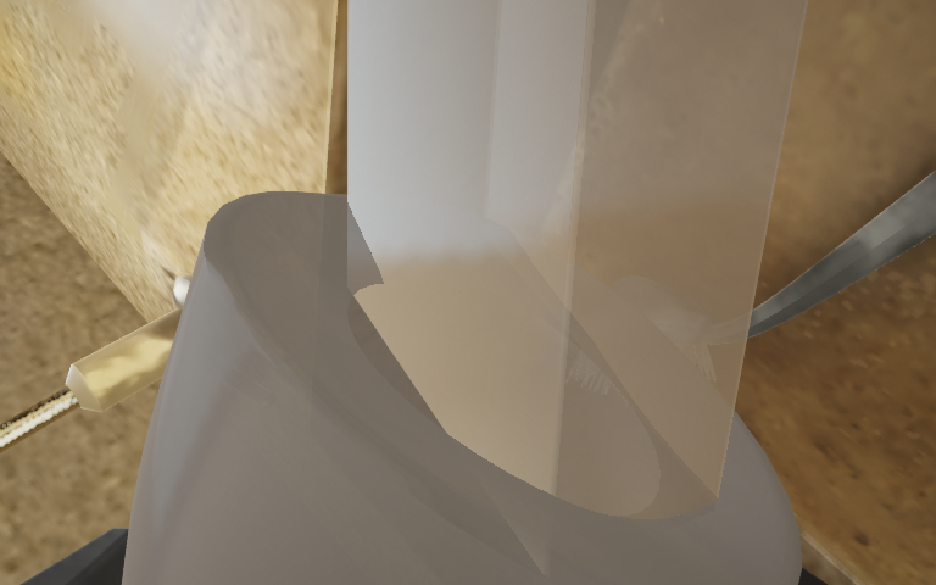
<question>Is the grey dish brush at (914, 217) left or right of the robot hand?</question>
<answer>right</answer>
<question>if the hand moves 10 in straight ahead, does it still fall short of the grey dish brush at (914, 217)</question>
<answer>Nope.</answer>
